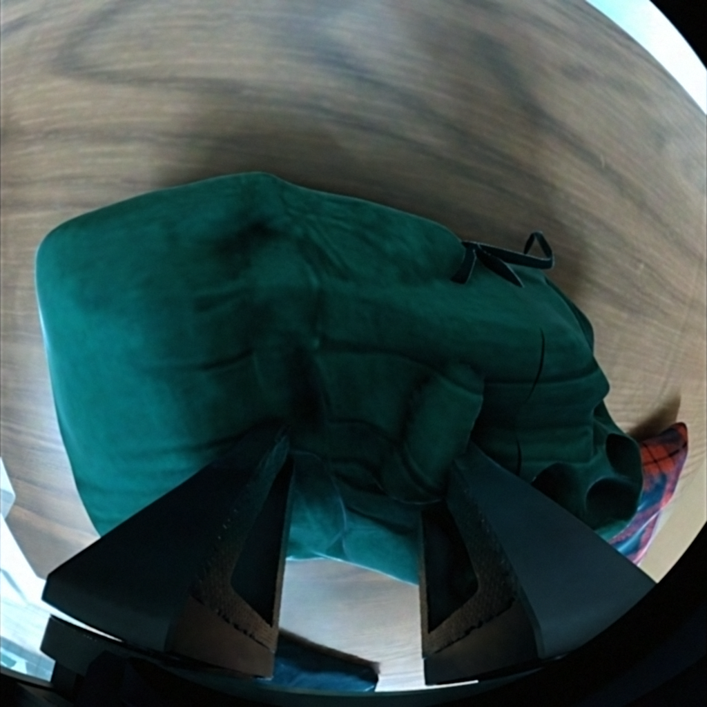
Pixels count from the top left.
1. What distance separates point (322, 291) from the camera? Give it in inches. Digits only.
2.7
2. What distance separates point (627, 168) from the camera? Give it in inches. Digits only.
4.7
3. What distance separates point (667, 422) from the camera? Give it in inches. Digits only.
7.7
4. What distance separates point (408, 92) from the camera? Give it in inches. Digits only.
4.0
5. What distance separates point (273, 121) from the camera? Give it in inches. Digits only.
3.9
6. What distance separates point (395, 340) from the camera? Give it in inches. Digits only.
2.8
